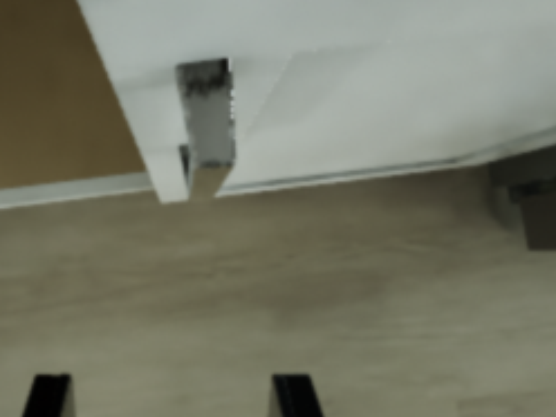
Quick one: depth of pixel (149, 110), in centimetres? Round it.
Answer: 21 centimetres
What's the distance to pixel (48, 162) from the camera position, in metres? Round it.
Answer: 0.61 metres
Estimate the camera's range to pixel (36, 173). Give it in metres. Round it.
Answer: 0.61 metres
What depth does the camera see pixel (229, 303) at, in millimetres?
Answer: 777 millimetres
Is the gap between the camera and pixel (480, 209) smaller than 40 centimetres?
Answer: no
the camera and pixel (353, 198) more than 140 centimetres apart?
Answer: no
